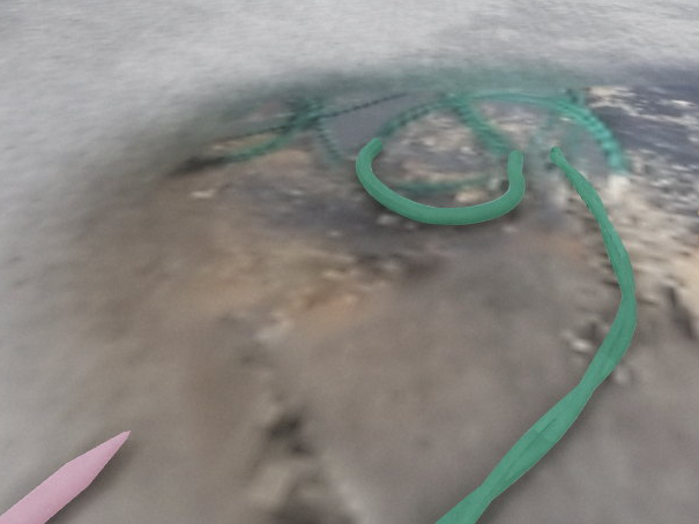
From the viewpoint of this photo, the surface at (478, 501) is 132 millimeters away.
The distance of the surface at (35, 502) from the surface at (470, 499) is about 107 millimeters.
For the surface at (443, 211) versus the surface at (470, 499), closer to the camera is the surface at (470, 499).
